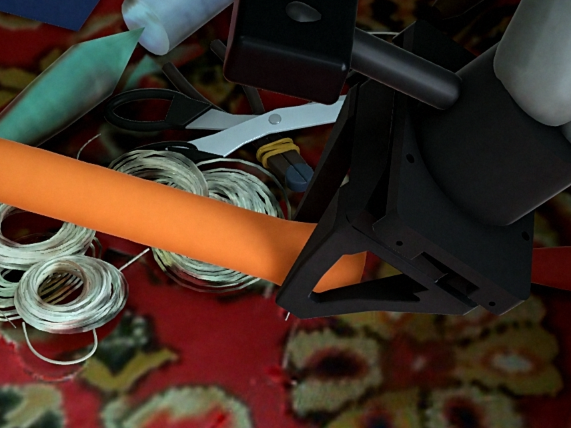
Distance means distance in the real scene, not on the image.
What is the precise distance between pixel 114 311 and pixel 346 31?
24.7cm

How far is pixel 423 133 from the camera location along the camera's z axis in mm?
961

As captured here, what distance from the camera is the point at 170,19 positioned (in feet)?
4.054

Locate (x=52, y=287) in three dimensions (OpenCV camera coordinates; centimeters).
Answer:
(-10.0, 3.1, 115.3)

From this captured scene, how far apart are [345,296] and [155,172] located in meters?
0.187

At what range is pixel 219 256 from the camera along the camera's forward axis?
101.9cm

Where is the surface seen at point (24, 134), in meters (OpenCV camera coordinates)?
(-0.117, -0.036, 1.200)

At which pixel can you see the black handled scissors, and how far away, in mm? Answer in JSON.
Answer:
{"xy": [251, 130], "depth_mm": 1208}

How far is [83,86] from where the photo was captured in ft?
3.981

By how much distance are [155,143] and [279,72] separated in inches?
11.30

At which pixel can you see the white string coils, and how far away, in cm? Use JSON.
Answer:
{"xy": [25, 293], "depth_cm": 113.9}

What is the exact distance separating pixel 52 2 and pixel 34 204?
0.960ft

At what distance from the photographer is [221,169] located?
1205mm

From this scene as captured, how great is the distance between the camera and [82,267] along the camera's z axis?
115.2 centimetres

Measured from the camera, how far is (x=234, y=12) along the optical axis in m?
0.944

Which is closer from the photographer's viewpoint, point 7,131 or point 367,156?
point 367,156

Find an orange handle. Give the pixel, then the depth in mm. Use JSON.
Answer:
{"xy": [52, 182], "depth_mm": 1005}

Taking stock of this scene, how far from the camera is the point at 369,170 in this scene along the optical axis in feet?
3.180

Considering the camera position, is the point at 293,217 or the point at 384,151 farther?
the point at 293,217

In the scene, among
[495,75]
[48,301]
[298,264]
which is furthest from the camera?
[48,301]
